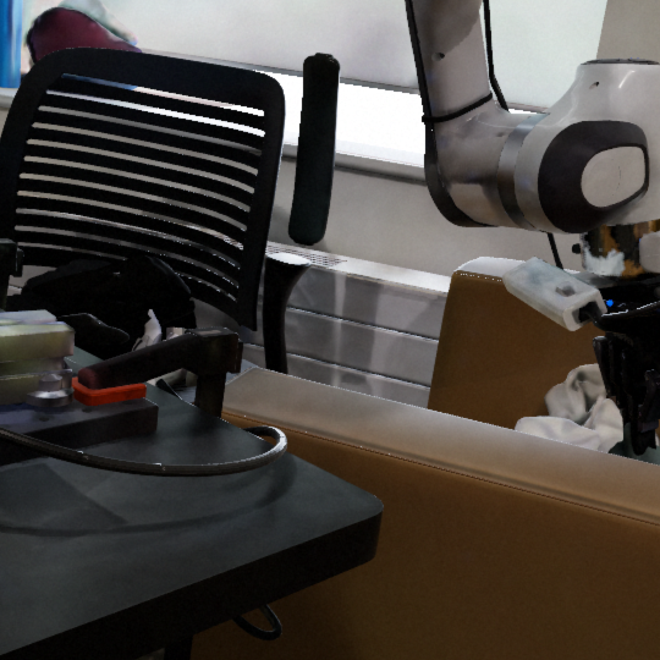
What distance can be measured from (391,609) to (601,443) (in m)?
0.595

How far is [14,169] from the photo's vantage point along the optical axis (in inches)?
61.54

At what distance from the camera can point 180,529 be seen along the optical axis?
1.521 feet

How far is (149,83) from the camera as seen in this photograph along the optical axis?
5.131 feet

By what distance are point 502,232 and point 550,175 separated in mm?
833

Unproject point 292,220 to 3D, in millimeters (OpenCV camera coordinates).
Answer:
(-50, -148, 1412)

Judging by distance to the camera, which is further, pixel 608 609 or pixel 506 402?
pixel 506 402

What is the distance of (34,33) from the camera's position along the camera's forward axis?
85.98 inches

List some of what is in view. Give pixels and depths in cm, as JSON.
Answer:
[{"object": "blue container", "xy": [4, 75], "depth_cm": 210.4}]

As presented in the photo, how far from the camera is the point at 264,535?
46.8 cm

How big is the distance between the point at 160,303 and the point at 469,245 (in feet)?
1.658

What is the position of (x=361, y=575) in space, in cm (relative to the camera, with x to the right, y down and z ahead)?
(2.3, 18.0, 76.4)

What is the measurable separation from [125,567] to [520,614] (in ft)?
1.237

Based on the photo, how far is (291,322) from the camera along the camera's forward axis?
1670mm

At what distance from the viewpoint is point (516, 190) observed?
820mm

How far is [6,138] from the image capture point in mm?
1553

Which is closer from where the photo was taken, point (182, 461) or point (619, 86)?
point (182, 461)

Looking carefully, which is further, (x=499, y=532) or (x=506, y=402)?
(x=506, y=402)
